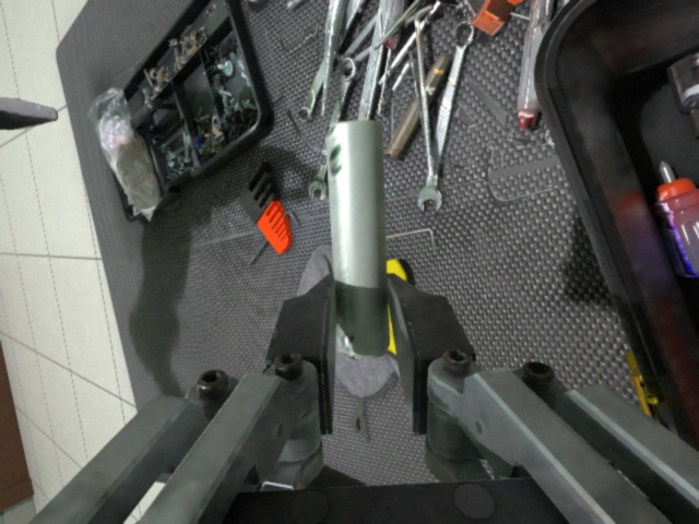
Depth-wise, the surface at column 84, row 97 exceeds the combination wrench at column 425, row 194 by 39 centimetres.
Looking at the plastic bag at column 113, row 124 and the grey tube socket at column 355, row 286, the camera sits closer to the grey tube socket.
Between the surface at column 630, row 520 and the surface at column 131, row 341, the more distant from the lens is the surface at column 131, row 341.
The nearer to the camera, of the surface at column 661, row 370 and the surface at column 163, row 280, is the surface at column 661, row 370.
